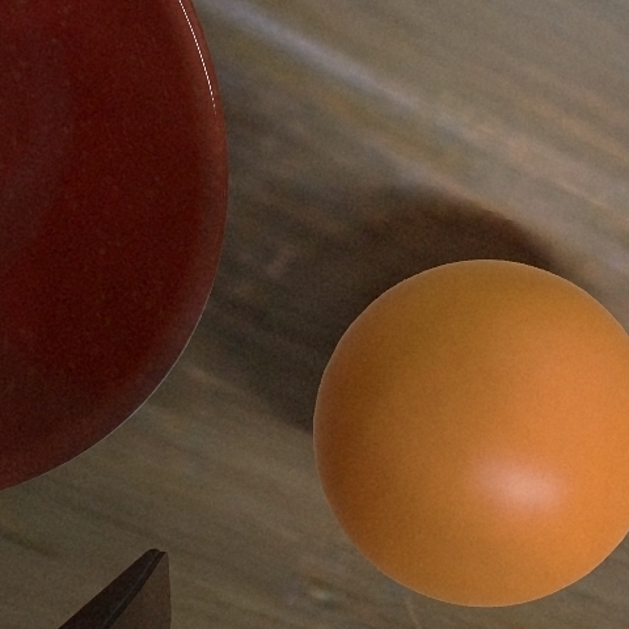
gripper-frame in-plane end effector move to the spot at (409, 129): Left: 0.007 metres, then up: 0.063 metres
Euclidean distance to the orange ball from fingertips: 0.053 metres
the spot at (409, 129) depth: 0.269 metres
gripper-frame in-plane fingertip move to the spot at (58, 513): Left: 0.105 metres, then down: 0.041 metres
